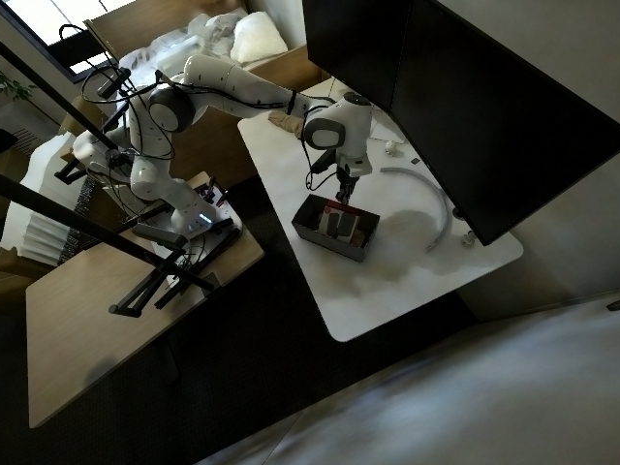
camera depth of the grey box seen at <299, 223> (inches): 36.4
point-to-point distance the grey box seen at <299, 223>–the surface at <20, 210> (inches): 68.9
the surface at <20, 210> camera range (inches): 51.4
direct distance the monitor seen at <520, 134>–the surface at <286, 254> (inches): 60.0
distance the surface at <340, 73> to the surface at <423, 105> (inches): 20.3
